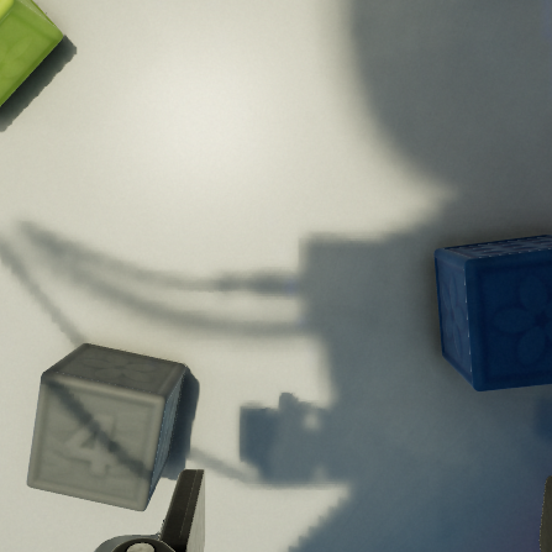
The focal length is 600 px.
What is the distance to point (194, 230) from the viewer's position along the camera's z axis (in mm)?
288

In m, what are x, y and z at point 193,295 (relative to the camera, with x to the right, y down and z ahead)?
(-0.041, 0.010, 0.293)

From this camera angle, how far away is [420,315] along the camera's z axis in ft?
0.958

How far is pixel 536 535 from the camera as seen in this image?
0.306 meters

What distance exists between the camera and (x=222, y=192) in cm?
28.6

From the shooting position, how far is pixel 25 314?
295 mm

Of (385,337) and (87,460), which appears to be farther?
(385,337)

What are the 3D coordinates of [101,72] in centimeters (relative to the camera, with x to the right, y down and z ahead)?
(-8.1, -9.4, 28.0)

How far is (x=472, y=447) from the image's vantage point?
0.985 ft

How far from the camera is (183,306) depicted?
29.3 centimetres

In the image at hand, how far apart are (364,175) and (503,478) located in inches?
6.57

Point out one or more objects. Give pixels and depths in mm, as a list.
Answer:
- dark blue cube (547,284): 235 mm
- gray cube (132,422): 245 mm

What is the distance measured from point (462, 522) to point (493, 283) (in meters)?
0.143

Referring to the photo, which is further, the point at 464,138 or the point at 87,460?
the point at 464,138

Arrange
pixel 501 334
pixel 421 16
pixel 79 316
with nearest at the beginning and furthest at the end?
1. pixel 501 334
2. pixel 421 16
3. pixel 79 316

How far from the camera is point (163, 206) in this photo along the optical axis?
287 millimetres

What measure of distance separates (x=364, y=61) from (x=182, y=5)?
0.283ft

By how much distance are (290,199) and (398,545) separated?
187 mm
